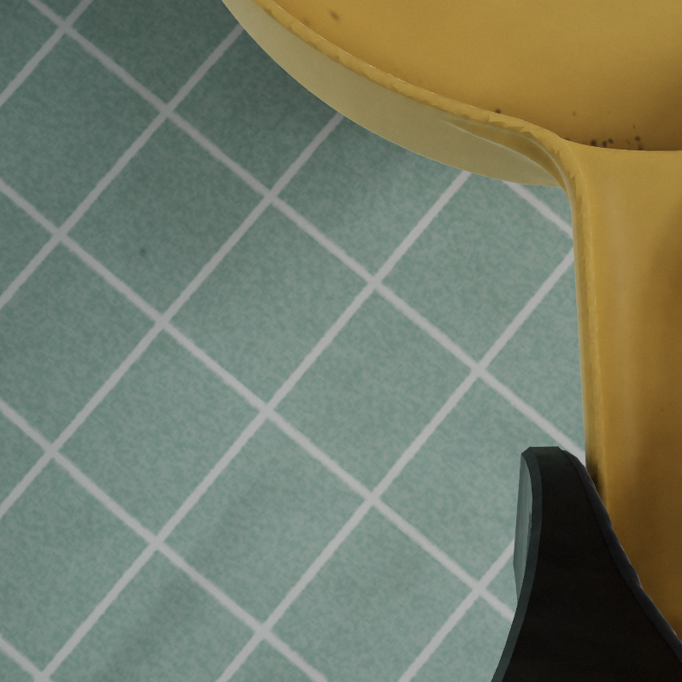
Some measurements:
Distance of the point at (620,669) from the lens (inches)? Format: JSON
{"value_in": 2.6}

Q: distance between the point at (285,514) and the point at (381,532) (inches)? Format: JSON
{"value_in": 1.1}

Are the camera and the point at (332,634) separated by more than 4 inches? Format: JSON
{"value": true}

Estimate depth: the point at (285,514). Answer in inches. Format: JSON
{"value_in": 9.4}

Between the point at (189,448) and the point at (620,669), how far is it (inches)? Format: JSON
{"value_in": 7.3}

